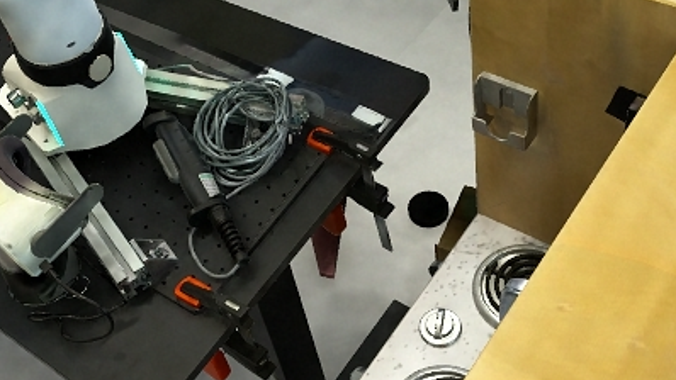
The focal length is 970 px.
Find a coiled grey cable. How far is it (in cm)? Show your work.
Location: (284, 102)
Edge pixels: (203, 152), (291, 108)
Apparent size = √((291 - 203)² + (152 - 108)²) = 98 px
True size ≈ 12.7 cm
Distance = focal length × true size / apparent size = 970 × 12.7 / 98 = 125.7 cm
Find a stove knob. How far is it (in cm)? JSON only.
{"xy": [445, 328], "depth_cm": 120.9}
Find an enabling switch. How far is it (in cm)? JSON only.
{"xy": [187, 172], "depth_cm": 121.3}
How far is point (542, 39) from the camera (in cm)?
102.0
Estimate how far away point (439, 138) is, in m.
2.156
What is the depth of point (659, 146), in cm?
82.8
